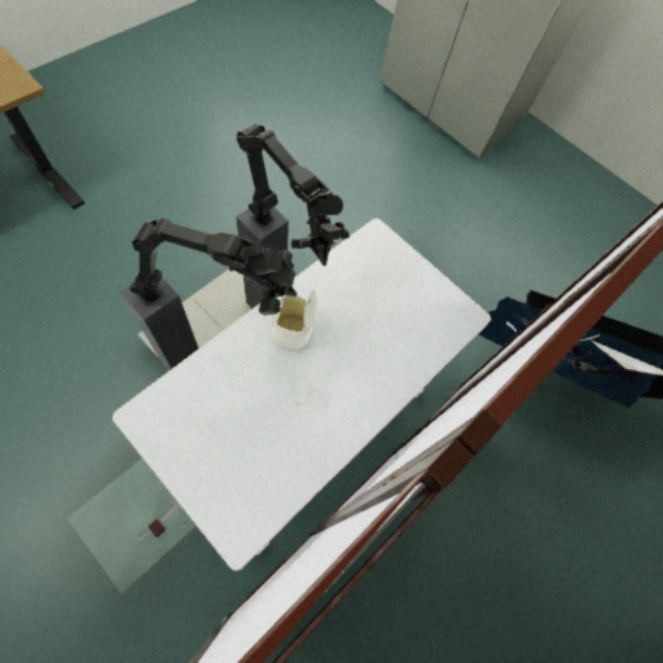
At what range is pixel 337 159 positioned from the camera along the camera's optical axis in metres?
2.969

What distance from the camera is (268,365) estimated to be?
1543mm

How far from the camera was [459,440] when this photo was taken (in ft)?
1.534

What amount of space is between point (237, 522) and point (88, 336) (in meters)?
1.437

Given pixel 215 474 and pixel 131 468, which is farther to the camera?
pixel 131 468

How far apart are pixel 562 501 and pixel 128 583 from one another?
1.929 m

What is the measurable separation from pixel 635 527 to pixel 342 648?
1.445m

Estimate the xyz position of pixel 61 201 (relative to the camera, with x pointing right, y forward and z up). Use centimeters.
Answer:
(-149.5, 262.3, 72.1)

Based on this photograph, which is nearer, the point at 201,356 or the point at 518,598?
the point at 201,356

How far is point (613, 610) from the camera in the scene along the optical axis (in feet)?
6.688

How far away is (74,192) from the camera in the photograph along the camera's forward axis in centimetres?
261.5

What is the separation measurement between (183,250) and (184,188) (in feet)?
1.419

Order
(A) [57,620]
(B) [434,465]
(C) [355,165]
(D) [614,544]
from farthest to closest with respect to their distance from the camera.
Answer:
(C) [355,165] → (D) [614,544] → (A) [57,620] → (B) [434,465]

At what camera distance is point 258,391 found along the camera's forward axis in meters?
1.502

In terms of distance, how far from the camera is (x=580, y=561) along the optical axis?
2.110m

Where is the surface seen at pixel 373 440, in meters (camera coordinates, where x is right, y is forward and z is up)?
(0.199, 2.240, -0.518)

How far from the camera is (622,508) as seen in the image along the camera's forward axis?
2230mm

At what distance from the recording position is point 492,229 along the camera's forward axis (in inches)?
112.71

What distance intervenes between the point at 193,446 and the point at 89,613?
1.012m

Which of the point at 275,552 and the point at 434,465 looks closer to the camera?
the point at 434,465

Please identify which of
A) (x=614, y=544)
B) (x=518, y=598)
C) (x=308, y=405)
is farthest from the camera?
(x=614, y=544)

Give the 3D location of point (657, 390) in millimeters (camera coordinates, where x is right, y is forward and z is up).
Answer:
(1512, 2198, -273)

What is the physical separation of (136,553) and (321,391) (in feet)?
3.700
